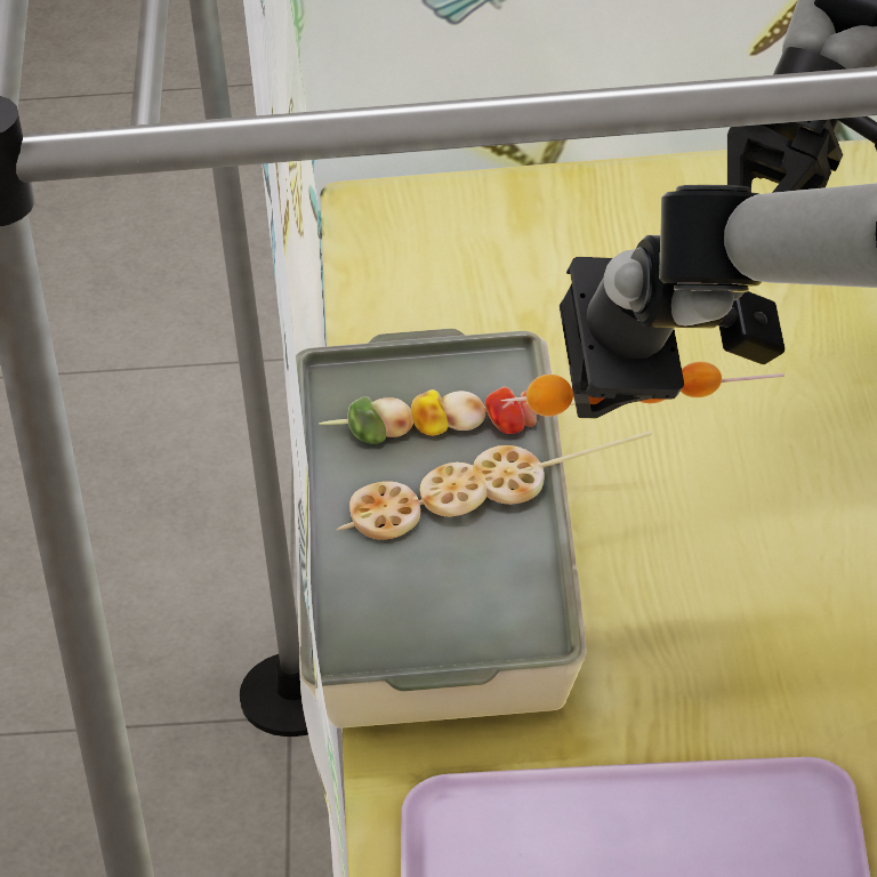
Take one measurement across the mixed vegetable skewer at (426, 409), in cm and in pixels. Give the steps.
Actual span ≈ 3.2 cm
Edge pixels: (425, 393), (428, 434)
Span in pixels = √((428 - 425)² + (434 - 393)²) = 41 px
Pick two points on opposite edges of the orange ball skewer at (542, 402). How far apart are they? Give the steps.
Actual span ≈ 2.7 cm
Edge pixels: (530, 383), (551, 416)
Span in pixels = √((551 - 530)² + (416 - 383)²) = 39 px
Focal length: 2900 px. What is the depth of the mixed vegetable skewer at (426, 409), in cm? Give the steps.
Distance = focal length × actual span / span in pixels = 2900 × 3.2 / 41 = 226.3 cm
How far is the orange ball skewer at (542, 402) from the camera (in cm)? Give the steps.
Distance = focal length × actual span / span in pixels = 2900 × 2.7 / 39 = 200.8 cm
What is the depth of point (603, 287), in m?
1.892
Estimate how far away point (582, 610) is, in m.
2.136
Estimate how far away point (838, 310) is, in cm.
238.1
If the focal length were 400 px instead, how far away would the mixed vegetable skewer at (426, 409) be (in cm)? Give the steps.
Distance = focal length × actual span / span in pixels = 400 × 3.2 / 41 = 31.2 cm
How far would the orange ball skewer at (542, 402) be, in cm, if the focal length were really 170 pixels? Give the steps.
Distance = focal length × actual span / span in pixels = 170 × 2.7 / 39 = 11.8 cm
